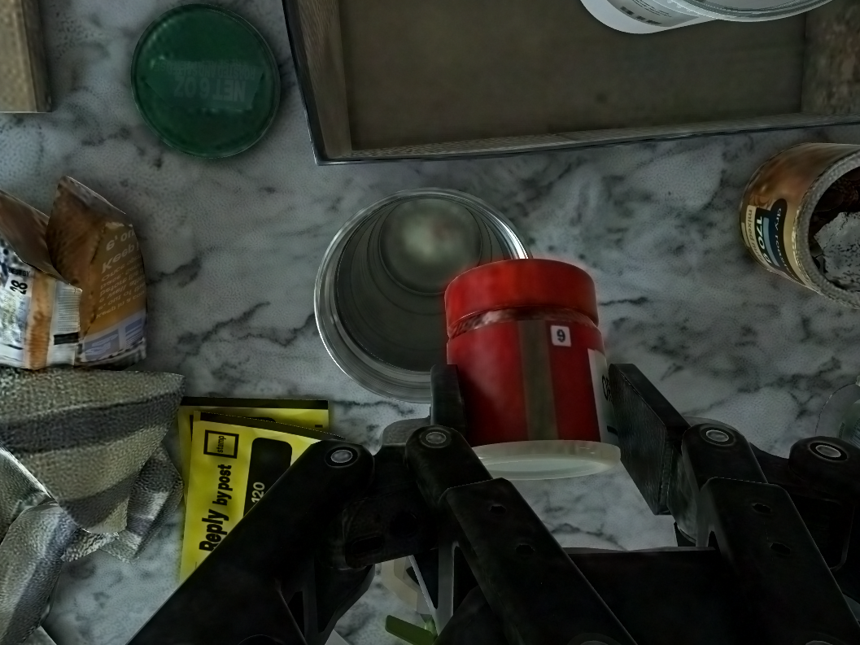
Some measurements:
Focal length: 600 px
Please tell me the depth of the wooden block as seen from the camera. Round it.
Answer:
about 14in
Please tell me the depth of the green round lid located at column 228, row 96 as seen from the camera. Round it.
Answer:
about 14in
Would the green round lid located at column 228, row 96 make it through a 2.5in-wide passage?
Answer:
no
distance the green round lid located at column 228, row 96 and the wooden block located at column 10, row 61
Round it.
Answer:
about 5in
